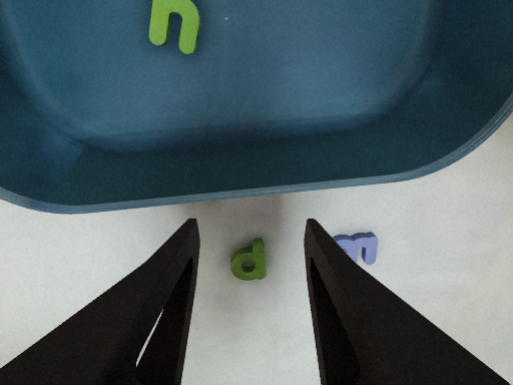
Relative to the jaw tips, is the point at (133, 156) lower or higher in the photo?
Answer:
The point at (133, 156) is higher in the photo.
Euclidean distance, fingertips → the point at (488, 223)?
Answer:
Distance from the claw tips to the point at (488, 223) is estimated at 19.9cm.
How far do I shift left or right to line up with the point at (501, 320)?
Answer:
The left/right displacement of the point at (501, 320) relative to the tool tip is 21.8cm right.
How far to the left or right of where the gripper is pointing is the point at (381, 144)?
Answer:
The lateral offset of the point at (381, 144) from the gripper fingertips is 6.6cm right.
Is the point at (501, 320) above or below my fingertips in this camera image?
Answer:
In the camera image, the point at (501, 320) is below the fingertips.
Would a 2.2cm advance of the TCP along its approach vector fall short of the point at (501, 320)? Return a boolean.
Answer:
True
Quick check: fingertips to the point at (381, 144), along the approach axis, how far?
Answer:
Along the tool axis, the point at (381, 144) sits beyond the tool tip by 5.1cm.
